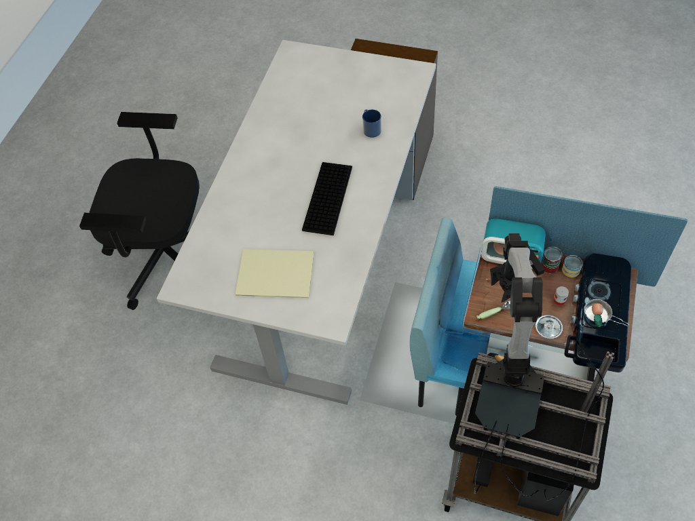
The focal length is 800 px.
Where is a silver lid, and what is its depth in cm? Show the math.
Position in the image: (546, 330)
Edges: (534, 326), (562, 326)
Apparent size = 562 - 534 = 28 px
Real size ≈ 10.0 cm
Depth = focal length · real size / apparent size = 800 · 10.0 / 28 = 285.7 cm
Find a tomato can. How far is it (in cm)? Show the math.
Position in the image: (554, 258)
Edges: (547, 272), (555, 247)
Apparent size = √((555 - 547)² + (272 - 247)²) = 26 px
Real size ≈ 10.3 cm
Depth = focal length · real size / apparent size = 800 · 10.3 / 26 = 316.9 cm
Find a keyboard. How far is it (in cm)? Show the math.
Position in the image: (325, 212)
Edges: (312, 194), (342, 202)
Apparent size = √((342 - 312)² + (202 - 194)²) = 31 px
Real size ≈ 13.2 cm
Depth = focal length · real size / apparent size = 800 · 13.2 / 31 = 340.6 cm
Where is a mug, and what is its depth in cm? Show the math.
Position in the image: (371, 126)
Edges: (371, 109), (371, 137)
Apparent size = 137 - 109 = 28 px
Real size ≈ 11.9 cm
Depth = focal length · real size / apparent size = 800 · 11.9 / 28 = 340.0 cm
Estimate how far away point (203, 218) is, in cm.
324.1
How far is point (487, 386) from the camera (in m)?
2.75
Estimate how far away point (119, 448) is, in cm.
346.8
